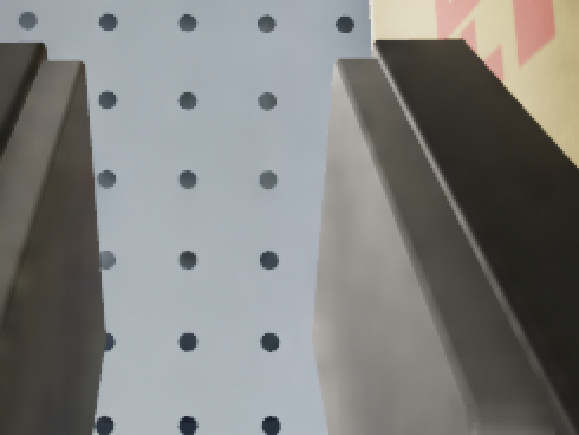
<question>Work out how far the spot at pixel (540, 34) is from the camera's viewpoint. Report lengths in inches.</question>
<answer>5.1 in</answer>
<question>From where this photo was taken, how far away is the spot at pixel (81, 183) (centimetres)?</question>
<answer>5.8 cm</answer>
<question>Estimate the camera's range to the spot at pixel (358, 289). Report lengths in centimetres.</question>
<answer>5.4 cm</answer>
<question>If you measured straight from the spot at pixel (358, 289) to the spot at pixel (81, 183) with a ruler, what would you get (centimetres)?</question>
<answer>2.0 cm</answer>
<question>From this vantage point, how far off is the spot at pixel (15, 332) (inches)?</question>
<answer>1.5 in</answer>
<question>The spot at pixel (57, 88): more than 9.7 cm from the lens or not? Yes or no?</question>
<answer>no</answer>
